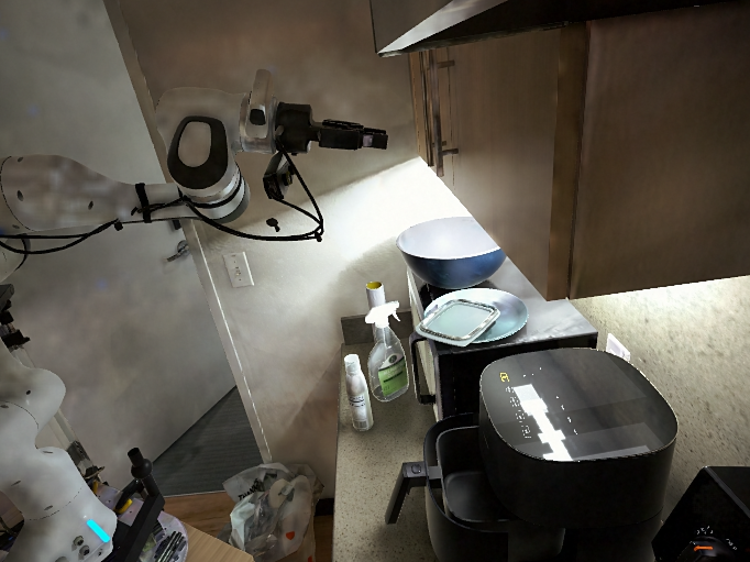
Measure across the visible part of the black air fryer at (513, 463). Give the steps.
Real span ≈ 40.9 cm
Edge pixels: (423, 447), (666, 491)
Span in pixels = √((666 - 423)² + (491 - 447)²) = 247 px
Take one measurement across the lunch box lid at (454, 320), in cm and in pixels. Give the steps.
Real span ≈ 14.5 cm
Edge pixels: (425, 313), (490, 329)
Span in pixels = √((490 - 425)² + (329 - 313)²) = 67 px
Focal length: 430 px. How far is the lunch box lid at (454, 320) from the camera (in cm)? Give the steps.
Depth = focal length · real span / span in pixels = 430 · 14.5 / 67 = 93.1 cm
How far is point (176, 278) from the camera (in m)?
2.288
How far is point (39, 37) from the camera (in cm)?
164.6
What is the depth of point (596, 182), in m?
0.364
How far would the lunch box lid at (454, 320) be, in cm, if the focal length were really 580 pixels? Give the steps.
Depth = focal length · real span / span in pixels = 580 · 14.5 / 67 = 125.5 cm
